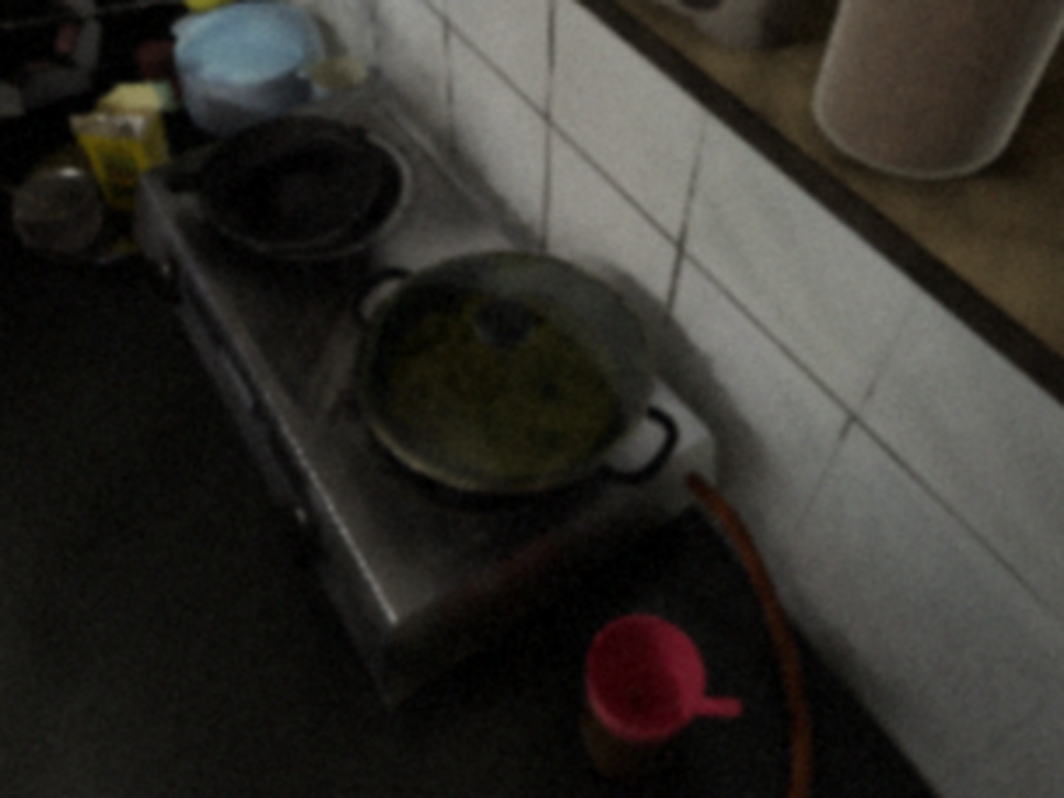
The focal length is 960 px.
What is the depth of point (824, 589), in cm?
82.5
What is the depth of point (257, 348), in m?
0.946
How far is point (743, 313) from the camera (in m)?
0.760
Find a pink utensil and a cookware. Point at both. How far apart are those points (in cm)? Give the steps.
Pink utensil: at (624, 694), depth ≈ 77.5 cm
Cookware: at (505, 376), depth ≈ 77.0 cm
Offset across the image ≈ 27.5 cm
Depth offset = 77.5 − 77.0 = 0.5 cm
Straight-line distance = √(offset across the image² + depth offset²) = √(27.5² + 0.5²) = 27.5 cm
